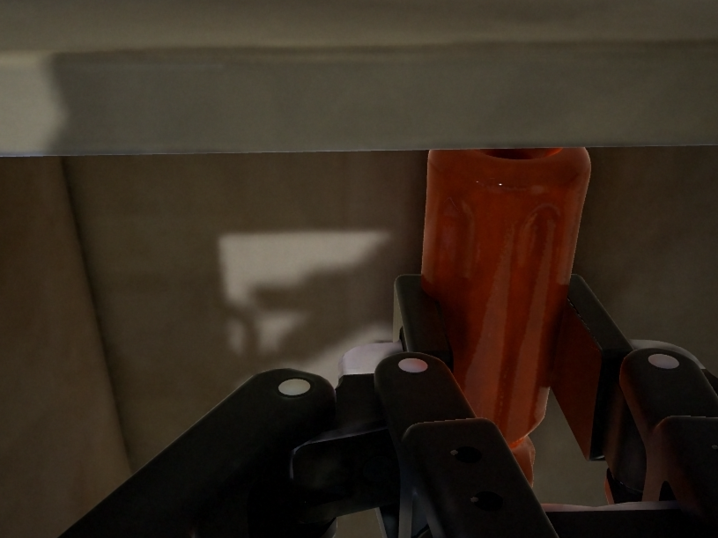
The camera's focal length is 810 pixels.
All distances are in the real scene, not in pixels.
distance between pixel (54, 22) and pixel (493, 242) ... 0.089 m
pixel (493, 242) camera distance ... 0.140 m
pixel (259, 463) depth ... 0.106 m
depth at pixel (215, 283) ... 0.179 m
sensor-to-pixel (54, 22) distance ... 0.066 m
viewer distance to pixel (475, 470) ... 0.094 m
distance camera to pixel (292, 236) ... 0.173 m
